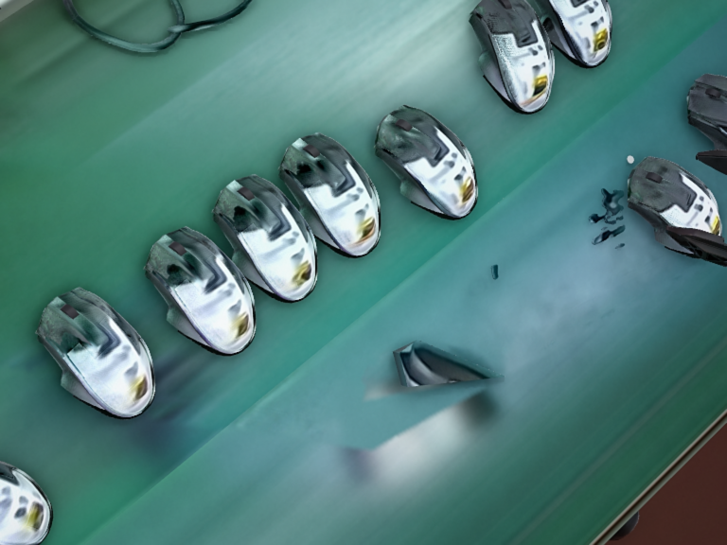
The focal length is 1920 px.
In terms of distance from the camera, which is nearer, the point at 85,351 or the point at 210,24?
the point at 85,351

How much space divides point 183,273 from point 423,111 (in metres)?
0.291

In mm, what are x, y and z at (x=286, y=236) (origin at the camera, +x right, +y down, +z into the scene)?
(-66, -31, 1646)

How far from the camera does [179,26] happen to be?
65.85 inches

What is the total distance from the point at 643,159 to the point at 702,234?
8.11 inches

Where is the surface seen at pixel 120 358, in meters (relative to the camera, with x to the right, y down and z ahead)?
(-0.197, 0.069, 1.558)

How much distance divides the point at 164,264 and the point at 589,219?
0.443m

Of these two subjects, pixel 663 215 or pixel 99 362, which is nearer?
pixel 99 362

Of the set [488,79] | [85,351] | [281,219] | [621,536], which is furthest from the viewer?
[621,536]

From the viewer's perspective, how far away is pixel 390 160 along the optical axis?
173.1cm

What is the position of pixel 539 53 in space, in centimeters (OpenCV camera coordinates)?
(16.4, -20.5, 180.0)

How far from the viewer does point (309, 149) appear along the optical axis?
5.510ft

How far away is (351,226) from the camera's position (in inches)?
66.31

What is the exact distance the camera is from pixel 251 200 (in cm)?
164.3

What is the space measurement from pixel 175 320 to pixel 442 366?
0.835 ft

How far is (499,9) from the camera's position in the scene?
5.909 feet

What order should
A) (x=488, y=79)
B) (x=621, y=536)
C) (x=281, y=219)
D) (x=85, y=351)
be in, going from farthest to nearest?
(x=621, y=536) > (x=488, y=79) > (x=281, y=219) > (x=85, y=351)

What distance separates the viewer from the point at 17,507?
1.499 m

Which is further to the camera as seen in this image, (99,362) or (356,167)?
(356,167)

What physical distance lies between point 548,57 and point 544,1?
60 millimetres

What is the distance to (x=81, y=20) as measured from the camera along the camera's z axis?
1.635m

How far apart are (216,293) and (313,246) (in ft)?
0.375

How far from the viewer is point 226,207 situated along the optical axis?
5.393ft
